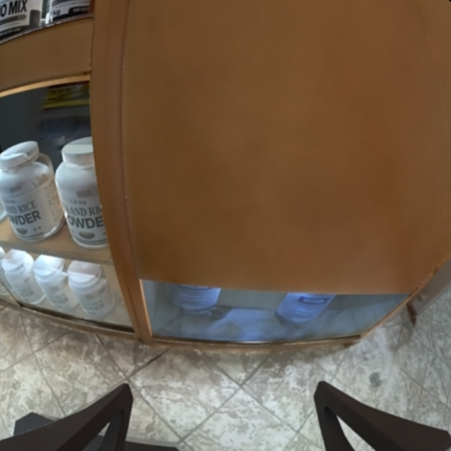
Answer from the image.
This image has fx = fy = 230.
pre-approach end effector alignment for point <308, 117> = right: 12 centimeters and up: 21 centimeters
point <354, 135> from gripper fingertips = 37 centimeters
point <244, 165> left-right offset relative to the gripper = right: 4 centimeters
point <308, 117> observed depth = 27 centimeters
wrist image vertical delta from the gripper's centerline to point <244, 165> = up: 14 centimeters
